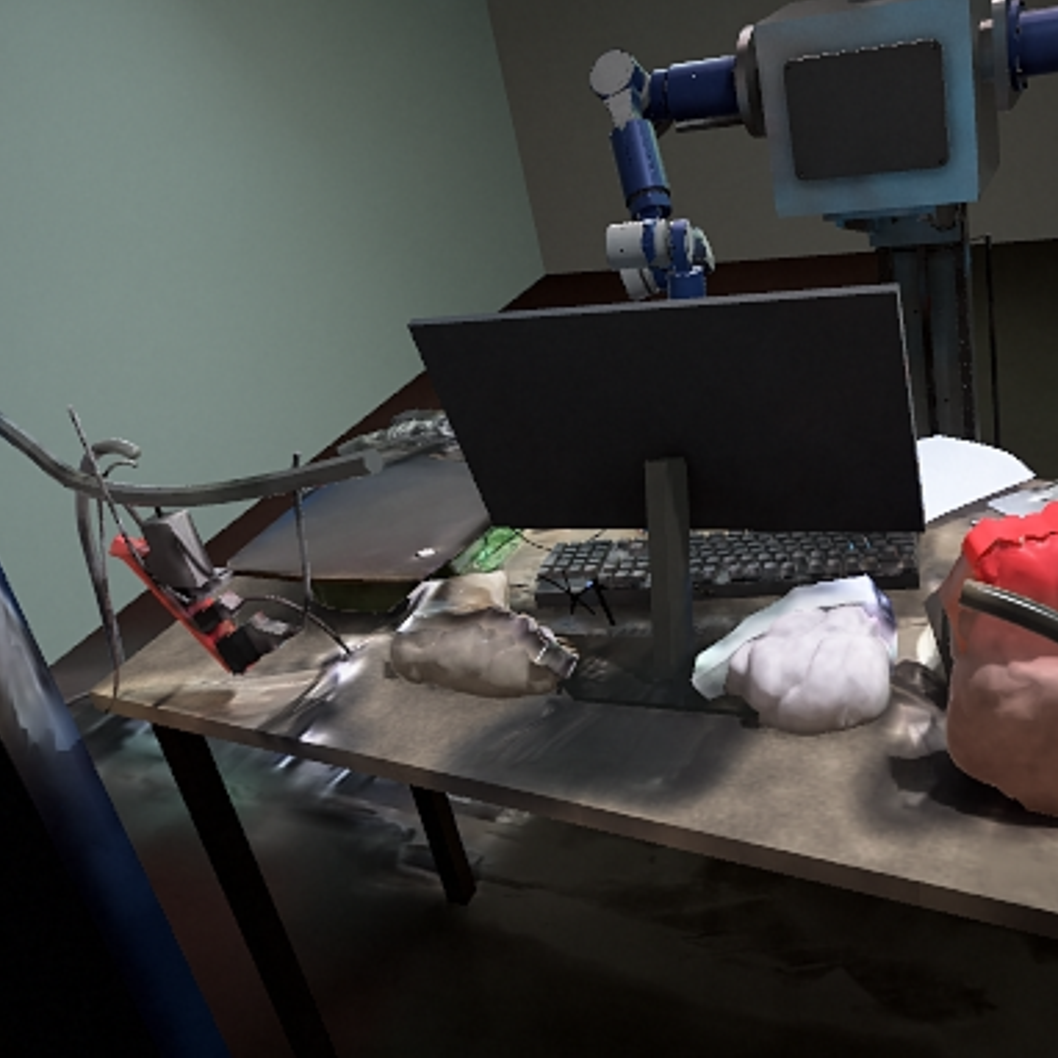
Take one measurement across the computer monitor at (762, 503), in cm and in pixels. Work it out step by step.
Physical size ≈ 48.2 cm
Edge pixels: (493, 523), (921, 492)
Apparent size = √((921 − 493)² + (523 − 492)²) = 429 px
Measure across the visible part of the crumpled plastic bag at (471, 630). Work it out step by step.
Physical size ≈ 21.2 cm
Edge pixels: (404, 616), (581, 653)
Apparent size = √((581 − 404)² + (653 − 616)²) = 181 px
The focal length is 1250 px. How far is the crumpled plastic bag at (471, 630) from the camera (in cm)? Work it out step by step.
Distance = focal length × physical size / apparent size = 1250 × 21.2 / 181 = 146.4 cm
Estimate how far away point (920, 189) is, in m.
1.702
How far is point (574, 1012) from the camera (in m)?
1.911
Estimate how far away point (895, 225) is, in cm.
196.4
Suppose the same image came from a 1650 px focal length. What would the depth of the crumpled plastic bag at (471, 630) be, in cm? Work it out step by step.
Distance = focal length × physical size / apparent size = 1650 × 21.2 / 181 = 193.3 cm
